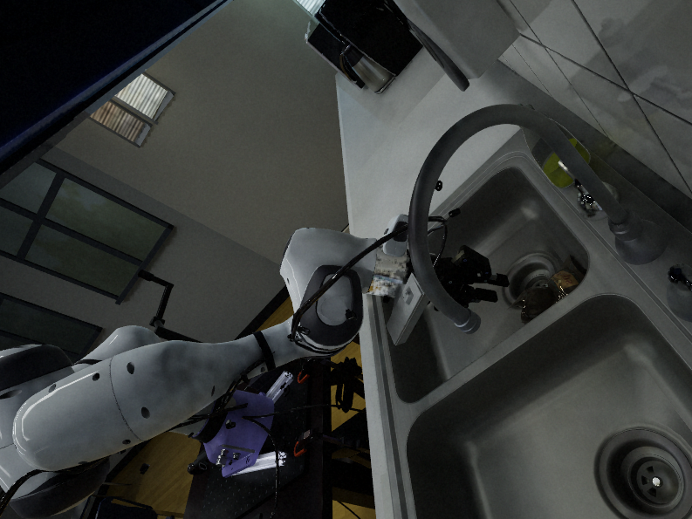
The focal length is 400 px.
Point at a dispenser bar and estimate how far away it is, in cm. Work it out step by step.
Pixel: (462, 84)
Opposite edges: (409, 19), (466, 88)
Apparent size = sqrt((466 - 409)^2 + (88 - 19)^2) = 89 px
Real size ≈ 13.4 cm
Distance = focal length * real size / apparent size = 400 * 13.4 / 89 = 60.2 cm
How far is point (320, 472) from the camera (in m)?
0.81
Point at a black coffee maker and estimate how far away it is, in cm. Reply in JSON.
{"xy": [389, 34], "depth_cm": 151.3}
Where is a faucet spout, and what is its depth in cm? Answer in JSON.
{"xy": [462, 314], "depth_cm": 38.9}
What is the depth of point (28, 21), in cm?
32.0
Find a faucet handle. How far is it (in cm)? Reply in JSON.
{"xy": [685, 276], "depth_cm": 40.5}
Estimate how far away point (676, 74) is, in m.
0.28
